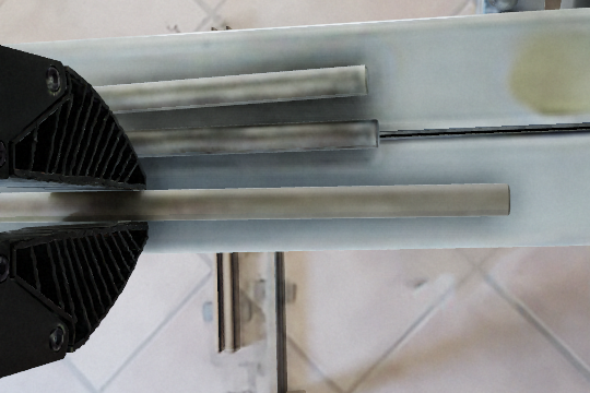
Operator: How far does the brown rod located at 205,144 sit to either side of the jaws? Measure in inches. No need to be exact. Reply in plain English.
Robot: I'd say 1 in right.
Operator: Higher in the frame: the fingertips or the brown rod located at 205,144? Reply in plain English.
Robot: In the frame, the brown rod located at 205,144 appears higher than the fingertips.
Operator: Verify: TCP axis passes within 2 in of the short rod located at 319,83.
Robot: Nope
